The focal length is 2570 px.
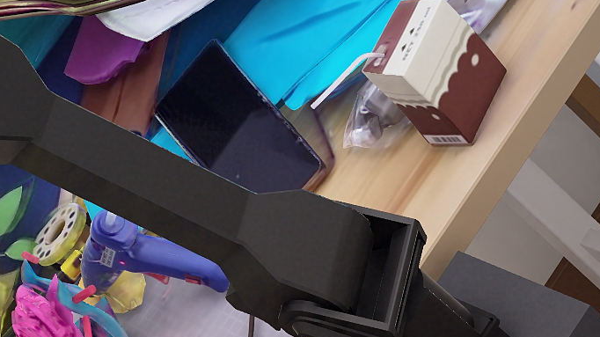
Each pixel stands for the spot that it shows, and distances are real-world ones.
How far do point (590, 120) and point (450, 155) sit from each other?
798mm

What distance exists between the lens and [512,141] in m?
1.754

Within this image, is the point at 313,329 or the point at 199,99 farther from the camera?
the point at 199,99

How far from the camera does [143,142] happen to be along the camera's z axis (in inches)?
61.02

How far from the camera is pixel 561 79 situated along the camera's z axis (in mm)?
1766

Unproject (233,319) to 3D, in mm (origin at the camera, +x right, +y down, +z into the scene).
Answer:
(-47, 108, 1833)

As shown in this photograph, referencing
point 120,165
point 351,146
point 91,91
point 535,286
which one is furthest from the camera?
point 91,91

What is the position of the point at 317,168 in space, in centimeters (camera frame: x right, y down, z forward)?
(1.2, 0.0, 185.6)

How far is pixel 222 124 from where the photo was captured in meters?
1.918

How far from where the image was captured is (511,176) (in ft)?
5.775

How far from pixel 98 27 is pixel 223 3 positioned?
0.348 ft

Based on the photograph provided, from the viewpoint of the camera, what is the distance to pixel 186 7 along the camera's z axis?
186.1 cm

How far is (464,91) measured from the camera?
1.764 metres

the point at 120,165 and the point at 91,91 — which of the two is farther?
the point at 91,91

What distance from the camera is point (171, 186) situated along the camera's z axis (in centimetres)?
154.6

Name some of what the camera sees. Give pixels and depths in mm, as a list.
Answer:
- brown printed carton (428, 44): 1742 mm
- round tape spool (70, 226): 1990 mm

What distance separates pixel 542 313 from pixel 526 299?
0.021 metres

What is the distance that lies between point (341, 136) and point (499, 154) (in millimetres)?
165
